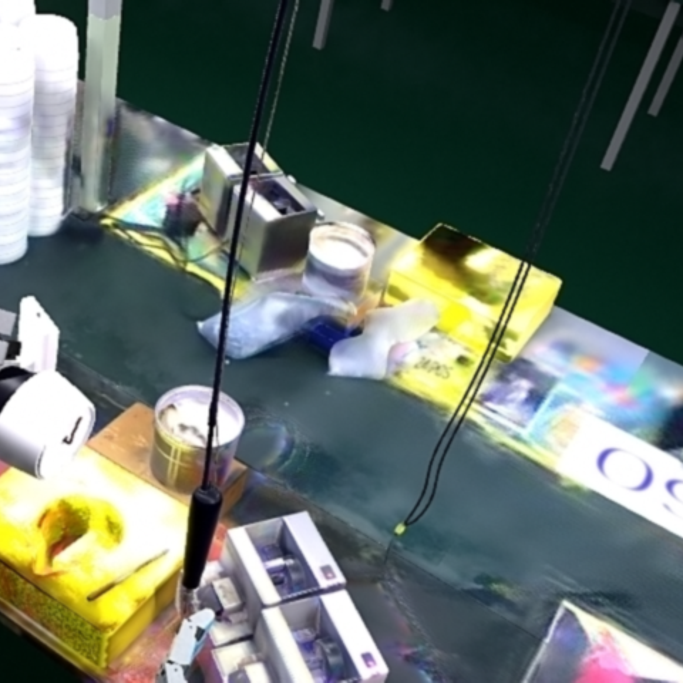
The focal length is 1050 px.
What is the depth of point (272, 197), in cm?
209.0
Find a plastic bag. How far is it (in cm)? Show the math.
Position in the image: (410, 322)
Edges: (343, 375), (421, 297)
Apparent size = sqrt((421 - 343)^2 + (375 - 297)^2) = 110 px
Actual size ≈ 19.9 cm
Depth = focal length * actual size / apparent size = 1050 * 19.9 / 110 = 190.0 cm
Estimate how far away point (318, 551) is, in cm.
137.3
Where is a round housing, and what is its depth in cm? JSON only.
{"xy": [57, 419], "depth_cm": 107.4}
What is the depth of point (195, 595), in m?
1.363
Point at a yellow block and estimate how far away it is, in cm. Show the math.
Position in the image: (7, 538)
Edges: (23, 613), (125, 470)
Apparent size = sqrt((125 - 23)^2 + (613 - 470)^2) = 176 px
Actual size ≈ 24.3 cm
Depth = focal length * actual size / apparent size = 1050 * 24.3 / 176 = 145.0 cm
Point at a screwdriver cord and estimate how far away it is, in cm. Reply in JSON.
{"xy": [262, 97], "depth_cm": 92.8}
